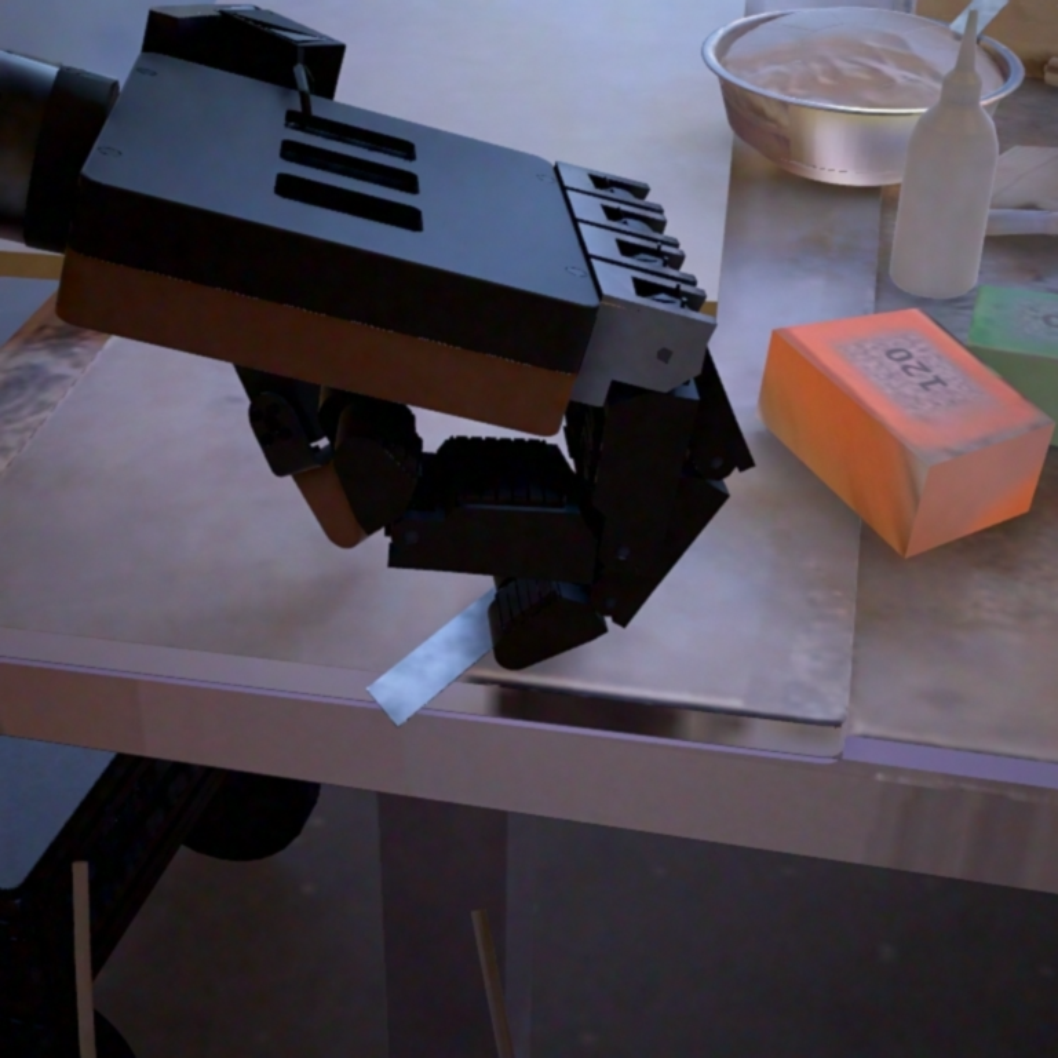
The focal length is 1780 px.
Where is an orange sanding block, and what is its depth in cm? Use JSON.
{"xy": [934, 466], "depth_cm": 56.2}
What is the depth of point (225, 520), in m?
0.591
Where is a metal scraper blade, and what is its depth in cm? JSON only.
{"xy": [424, 672], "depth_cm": 52.2}
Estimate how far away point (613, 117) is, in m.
0.873
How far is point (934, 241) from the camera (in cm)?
73.3
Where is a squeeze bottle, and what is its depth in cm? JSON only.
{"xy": [966, 177], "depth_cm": 71.6}
